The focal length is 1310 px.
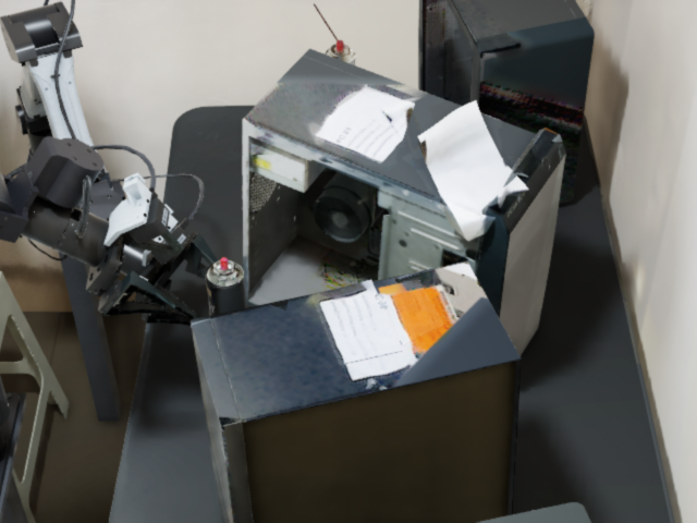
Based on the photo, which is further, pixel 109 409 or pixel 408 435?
pixel 109 409

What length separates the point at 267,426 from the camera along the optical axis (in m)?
1.377

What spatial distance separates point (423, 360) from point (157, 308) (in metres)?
0.353

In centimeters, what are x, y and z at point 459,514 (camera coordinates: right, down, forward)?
(13.1, 30.0, 155.7)

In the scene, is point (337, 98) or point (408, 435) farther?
point (337, 98)

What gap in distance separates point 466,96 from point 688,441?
80.1cm

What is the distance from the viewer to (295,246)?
2009mm

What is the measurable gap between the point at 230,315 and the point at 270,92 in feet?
1.264

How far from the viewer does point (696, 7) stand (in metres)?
1.645

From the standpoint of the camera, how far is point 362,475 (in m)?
1.466

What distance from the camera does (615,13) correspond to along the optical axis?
7.003ft

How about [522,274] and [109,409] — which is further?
[109,409]

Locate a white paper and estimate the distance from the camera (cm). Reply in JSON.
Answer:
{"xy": [465, 183], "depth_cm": 160.8}

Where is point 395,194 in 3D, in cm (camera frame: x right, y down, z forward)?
(5.9, -8.3, 163.5)

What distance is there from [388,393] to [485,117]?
47.8 cm

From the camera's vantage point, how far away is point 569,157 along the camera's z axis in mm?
2030

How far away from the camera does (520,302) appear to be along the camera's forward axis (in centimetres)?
175.8

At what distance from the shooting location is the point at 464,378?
1411 millimetres
